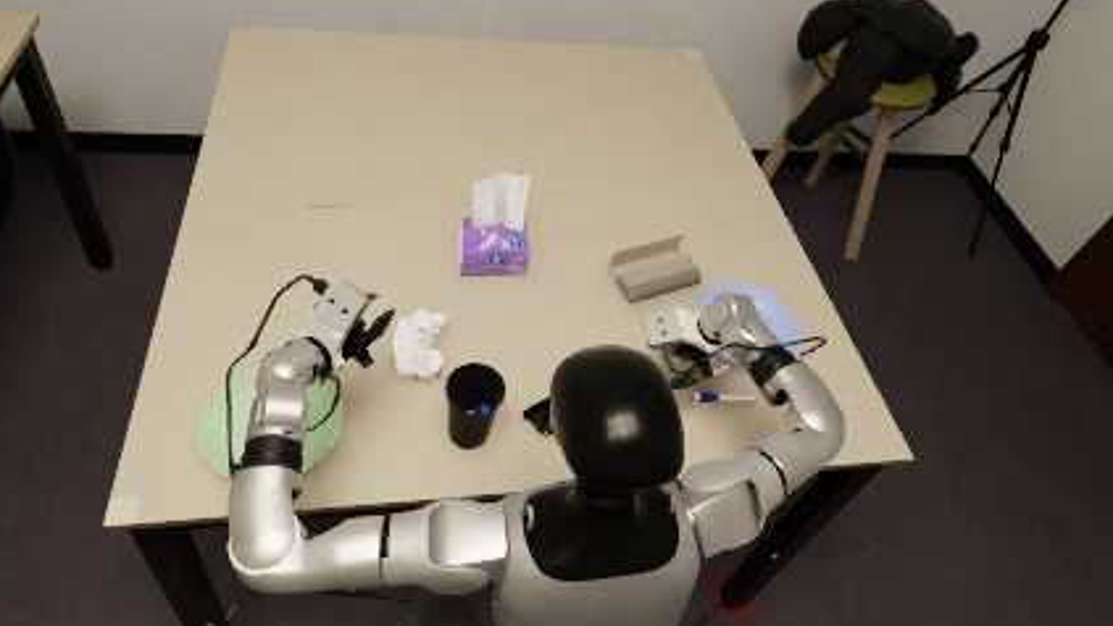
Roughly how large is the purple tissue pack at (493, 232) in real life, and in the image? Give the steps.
True span ~ 17.7 cm
Edges: (493, 176), (493, 276)
Apparent span = 276 - 176 = 100 px
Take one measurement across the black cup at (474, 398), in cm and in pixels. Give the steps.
True span ~ 12.8 cm
Edges: (474, 362), (474, 449)
Apparent span = 449 - 362 = 87 px
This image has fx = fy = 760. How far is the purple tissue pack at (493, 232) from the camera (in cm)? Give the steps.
Distance = focal length * true span / apparent span = 760 * 17.7 / 100 = 134.5 cm
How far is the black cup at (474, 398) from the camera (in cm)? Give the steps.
Distance = focal length * true span / apparent span = 760 * 12.8 / 87 = 111.8 cm
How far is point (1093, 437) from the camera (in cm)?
232.3
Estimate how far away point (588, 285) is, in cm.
136.7
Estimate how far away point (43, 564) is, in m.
1.600
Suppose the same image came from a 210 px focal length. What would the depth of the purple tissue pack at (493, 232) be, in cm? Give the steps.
Distance = focal length * true span / apparent span = 210 * 17.7 / 100 = 37.2 cm
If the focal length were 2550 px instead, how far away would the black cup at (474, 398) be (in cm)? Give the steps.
Distance = focal length * true span / apparent span = 2550 * 12.8 / 87 = 375.2 cm
